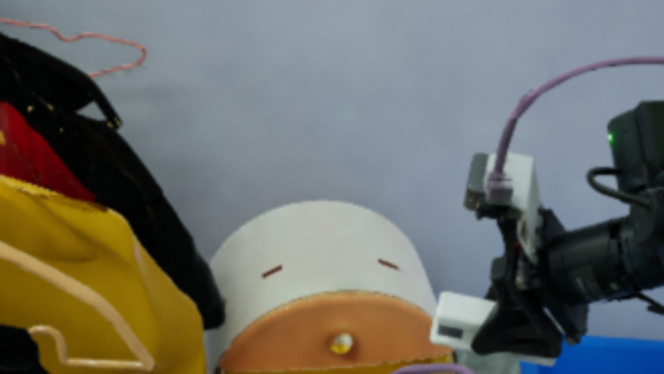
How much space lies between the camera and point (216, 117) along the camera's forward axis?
4.027 ft

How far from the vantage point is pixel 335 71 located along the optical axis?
1.20 meters

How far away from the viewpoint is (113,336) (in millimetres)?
869

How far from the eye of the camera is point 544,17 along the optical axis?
117.9 centimetres

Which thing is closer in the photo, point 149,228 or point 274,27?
point 149,228

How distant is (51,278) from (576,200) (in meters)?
0.73

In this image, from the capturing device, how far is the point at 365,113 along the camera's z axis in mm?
1229

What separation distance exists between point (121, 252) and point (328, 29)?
427mm

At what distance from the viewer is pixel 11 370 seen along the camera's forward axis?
76.1 cm

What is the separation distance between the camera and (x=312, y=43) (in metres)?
1.19

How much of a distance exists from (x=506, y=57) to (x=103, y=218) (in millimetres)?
527

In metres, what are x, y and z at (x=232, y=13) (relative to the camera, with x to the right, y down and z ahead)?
(-0.099, -0.172, 1.167)

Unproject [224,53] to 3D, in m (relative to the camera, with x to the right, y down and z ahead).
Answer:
(-0.109, -0.135, 1.190)

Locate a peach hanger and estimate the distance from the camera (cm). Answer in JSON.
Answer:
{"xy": [37, 264], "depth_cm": 71.8}

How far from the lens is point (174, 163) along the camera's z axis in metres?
1.26

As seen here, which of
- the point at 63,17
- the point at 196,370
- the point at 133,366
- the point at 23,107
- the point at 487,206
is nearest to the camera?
the point at 133,366

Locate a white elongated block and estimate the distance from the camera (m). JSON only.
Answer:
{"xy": [447, 324], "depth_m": 0.944}

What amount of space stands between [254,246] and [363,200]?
17.8 cm
